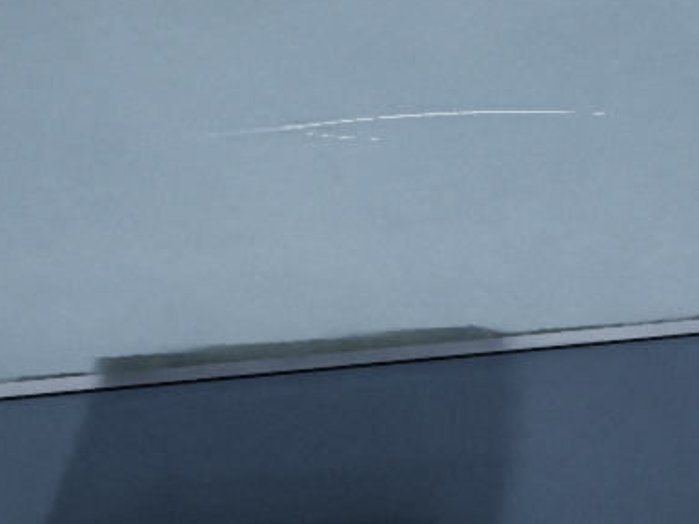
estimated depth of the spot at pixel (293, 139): 44.1 centimeters.
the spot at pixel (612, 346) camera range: 58.8 centimeters.
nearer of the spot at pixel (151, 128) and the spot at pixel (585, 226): The spot at pixel (151, 128).
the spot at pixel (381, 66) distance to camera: 40.8 centimeters.
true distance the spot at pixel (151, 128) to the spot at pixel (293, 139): 5.5 centimeters.
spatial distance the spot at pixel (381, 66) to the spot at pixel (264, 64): 4.3 centimeters.
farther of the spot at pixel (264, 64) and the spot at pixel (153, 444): The spot at pixel (153, 444).
